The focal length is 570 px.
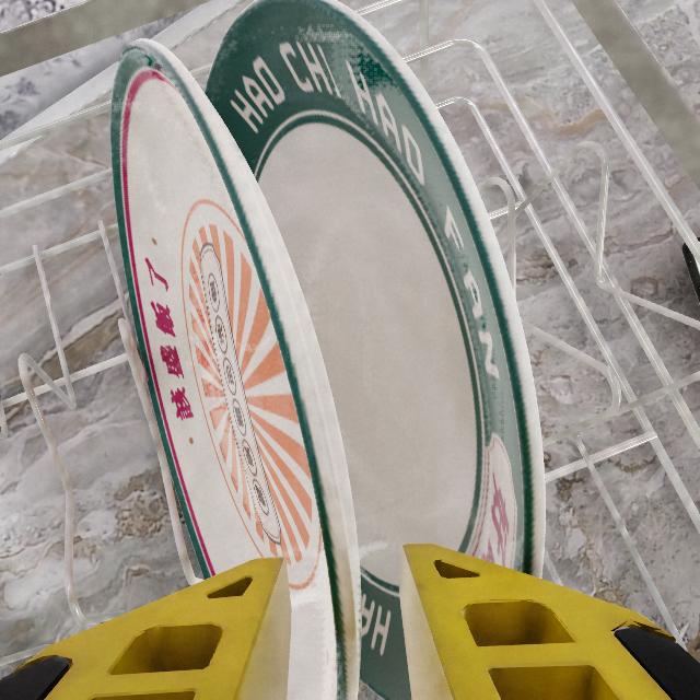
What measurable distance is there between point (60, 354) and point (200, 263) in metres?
0.103

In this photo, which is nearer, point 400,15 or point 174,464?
point 174,464

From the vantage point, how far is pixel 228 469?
0.660 ft

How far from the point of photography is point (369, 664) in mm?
159

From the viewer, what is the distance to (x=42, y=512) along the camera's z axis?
0.250 meters

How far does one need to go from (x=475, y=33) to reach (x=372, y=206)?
0.235 meters

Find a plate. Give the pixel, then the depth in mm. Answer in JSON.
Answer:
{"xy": [218, 343], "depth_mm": 168}

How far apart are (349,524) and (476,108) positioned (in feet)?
0.742

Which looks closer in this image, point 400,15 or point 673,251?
point 673,251

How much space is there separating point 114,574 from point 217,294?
0.152m

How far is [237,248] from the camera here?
0.134 meters

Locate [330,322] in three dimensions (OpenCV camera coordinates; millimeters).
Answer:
(-5, -8, 161)

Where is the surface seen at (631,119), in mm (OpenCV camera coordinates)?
(141, -115, 283)

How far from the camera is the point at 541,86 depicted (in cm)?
29.2

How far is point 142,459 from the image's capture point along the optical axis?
0.832 feet

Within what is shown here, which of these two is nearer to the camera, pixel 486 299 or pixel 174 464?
pixel 486 299

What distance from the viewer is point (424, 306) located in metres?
0.115

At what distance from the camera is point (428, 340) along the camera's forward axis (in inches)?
4.60

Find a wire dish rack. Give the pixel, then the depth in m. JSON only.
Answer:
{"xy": [561, 471], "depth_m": 0.210}
